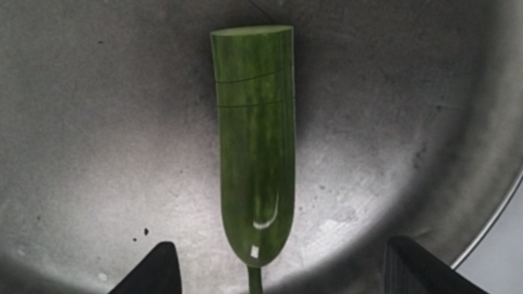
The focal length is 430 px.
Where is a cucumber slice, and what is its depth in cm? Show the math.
Pixel: (269, 43)
Edge pixels: (212, 57), (293, 47)
Apparent size = √((293 − 212)² + (57 − 47)²) = 82 px
True size ≈ 2.5 cm
Depth = focal length × true size / apparent size = 430 × 2.5 / 82 = 13.1 cm
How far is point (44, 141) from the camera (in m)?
0.158
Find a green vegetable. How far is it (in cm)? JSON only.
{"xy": [261, 241], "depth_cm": 13.8}
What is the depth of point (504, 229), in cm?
16.8
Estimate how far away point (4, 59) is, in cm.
15.3
